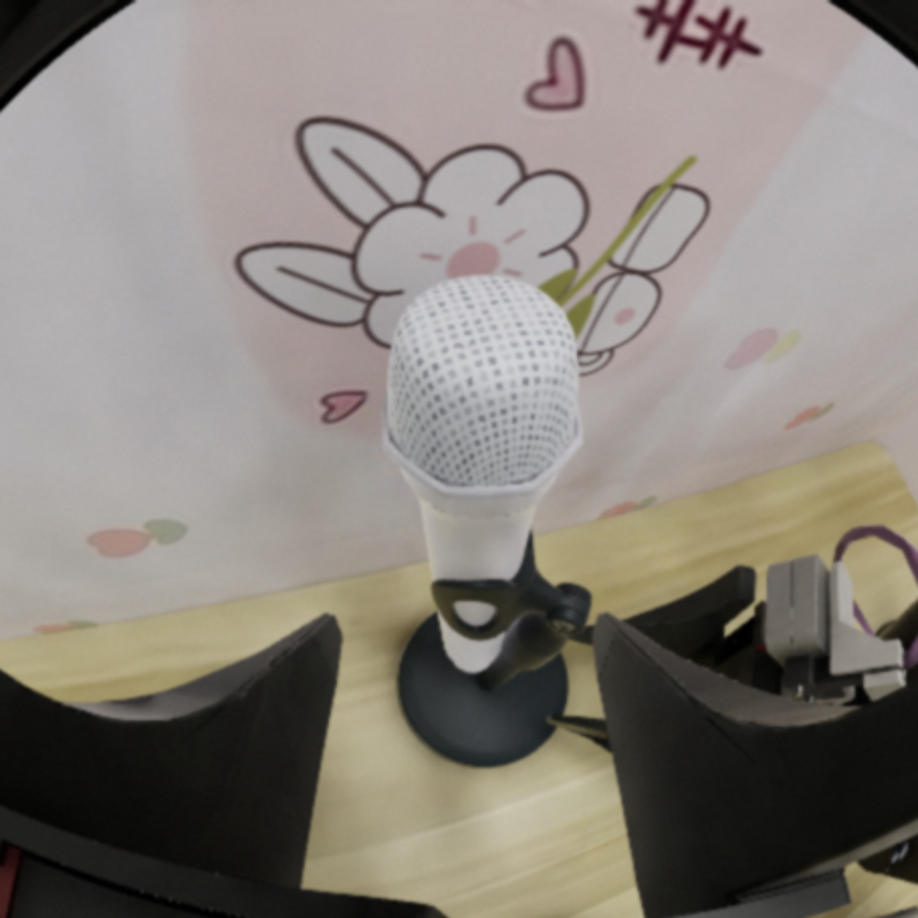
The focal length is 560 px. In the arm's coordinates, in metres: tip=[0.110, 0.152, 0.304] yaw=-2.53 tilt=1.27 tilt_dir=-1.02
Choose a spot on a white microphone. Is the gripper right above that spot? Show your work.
White microphone: at (507, 400)
Where the gripper would land: (405, 711)
Offset right in the picture: about -0.001 m
Offset up in the picture: about 0.025 m
Picture right, in the arm's axes = (cos(yaw), sin(yaw)) = (cos(-2.53), sin(-2.53)) = (-0.819, -0.574)
Picture up, in the arm's axes = (-sin(yaw), cos(yaw)) = (0.574, -0.819)
Move = offset right * picture right + offset up * picture up = -0.001 * (-0.819, -0.574) + 0.025 * (0.574, -0.819) = (0.015, -0.020) m
New position = tip + move = (0.110, 0.152) + (0.015, -0.020) = (0.125, 0.132) m
Length of the move = sqrt(0.015^2 + (-0.020)^2) = 0.025 m
Lined up (within 0.02 m)? 0.025 >= 0.02, so no
